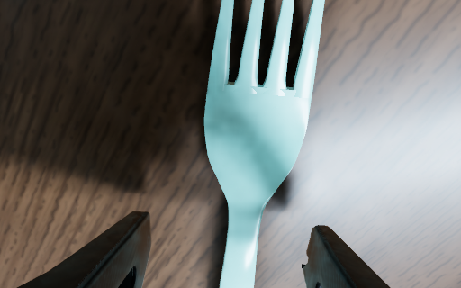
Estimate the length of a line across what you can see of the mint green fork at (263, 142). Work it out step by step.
Actual size ≈ 2.6 cm
Edges: (205, 135), (300, 147)
Size in pixels = √((300 - 205)² + (147 - 135)²) = 96 px
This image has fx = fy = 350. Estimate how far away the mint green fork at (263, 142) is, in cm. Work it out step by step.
Distance from the camera = focal length × actual size / size in pixels = 350 × 2.6 / 96 = 9.5 cm
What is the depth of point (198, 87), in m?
0.091
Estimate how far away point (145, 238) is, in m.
0.091
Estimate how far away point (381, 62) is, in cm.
8.6
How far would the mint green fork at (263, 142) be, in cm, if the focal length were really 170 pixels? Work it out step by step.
Distance from the camera = focal length × actual size / size in pixels = 170 × 2.6 / 96 = 4.6 cm
